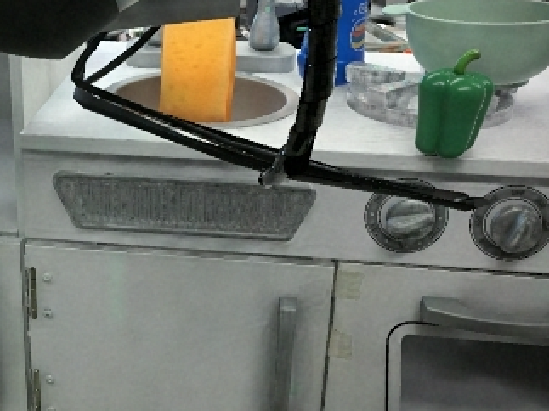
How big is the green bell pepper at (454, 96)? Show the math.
Actual size ≈ 6.6 cm
Edge pixels: (451, 159), (457, 61)
Size in the image = √((457 - 451)² + (159 - 61)²) = 98 px
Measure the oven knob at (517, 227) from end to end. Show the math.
Actual size ≈ 3.3 cm
Edge pixels: (494, 239), (538, 217)
Size in the image = √((538 - 494)² + (239 - 217)²) = 49 px
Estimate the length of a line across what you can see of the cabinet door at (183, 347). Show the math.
Actual size ≈ 23.7 cm
Edge pixels: (29, 333), (324, 361)
Size in the image = √((324 - 29)² + (361 - 333)²) = 296 px
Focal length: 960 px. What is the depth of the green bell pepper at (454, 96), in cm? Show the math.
Depth = focal length · actual size / size in the image = 960 · 6.6 / 98 = 64.7 cm
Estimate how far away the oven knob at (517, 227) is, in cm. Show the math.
Depth = focal length · actual size / size in the image = 960 · 3.3 / 49 = 64.7 cm
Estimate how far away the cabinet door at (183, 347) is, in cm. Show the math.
Depth = focal length · actual size / size in the image = 960 · 23.7 / 296 = 76.9 cm
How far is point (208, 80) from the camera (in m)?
0.73
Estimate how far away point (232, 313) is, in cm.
74.7
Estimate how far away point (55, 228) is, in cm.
74.0
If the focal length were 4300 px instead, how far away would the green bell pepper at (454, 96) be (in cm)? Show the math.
Depth = focal length · actual size / size in the image = 4300 · 6.6 / 98 = 289.6 cm
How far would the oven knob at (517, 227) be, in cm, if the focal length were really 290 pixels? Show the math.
Depth = focal length · actual size / size in the image = 290 · 3.3 / 49 = 19.5 cm
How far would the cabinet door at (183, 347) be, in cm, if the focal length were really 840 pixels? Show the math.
Depth = focal length · actual size / size in the image = 840 · 23.7 / 296 = 67.3 cm
